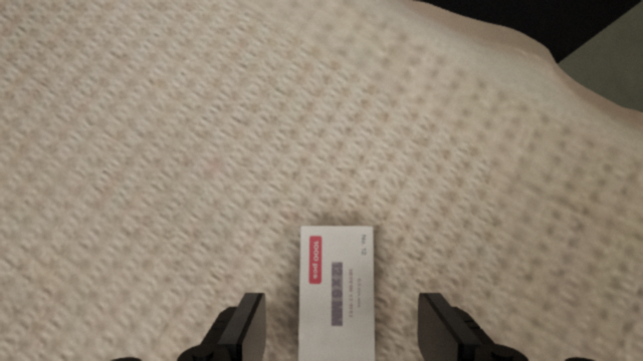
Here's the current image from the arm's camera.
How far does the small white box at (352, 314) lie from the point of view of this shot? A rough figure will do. approximately 14 centimeters
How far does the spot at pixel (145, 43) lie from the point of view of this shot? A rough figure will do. approximately 18 centimeters
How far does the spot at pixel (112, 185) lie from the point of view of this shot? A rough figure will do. approximately 17 centimeters
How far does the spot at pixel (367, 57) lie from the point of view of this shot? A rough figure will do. approximately 18 centimeters
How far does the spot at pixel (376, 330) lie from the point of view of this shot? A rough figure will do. approximately 16 centimeters
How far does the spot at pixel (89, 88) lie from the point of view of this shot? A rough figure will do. approximately 18 centimeters
